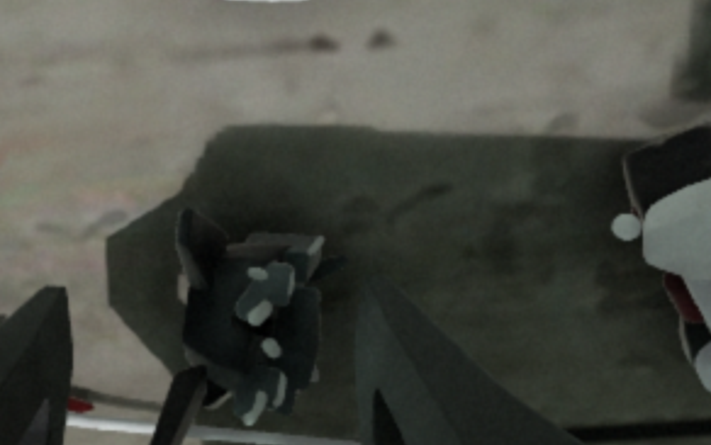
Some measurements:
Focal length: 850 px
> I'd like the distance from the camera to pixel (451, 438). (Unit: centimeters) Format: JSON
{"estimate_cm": 7.5}
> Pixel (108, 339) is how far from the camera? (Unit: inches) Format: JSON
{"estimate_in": 5.2}
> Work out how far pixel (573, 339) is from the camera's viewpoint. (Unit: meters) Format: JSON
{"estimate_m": 0.140}
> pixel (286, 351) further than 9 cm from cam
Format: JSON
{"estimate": true}
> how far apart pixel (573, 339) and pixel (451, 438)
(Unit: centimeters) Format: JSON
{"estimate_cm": 7.0}
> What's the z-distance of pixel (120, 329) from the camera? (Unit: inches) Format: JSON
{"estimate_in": 5.1}
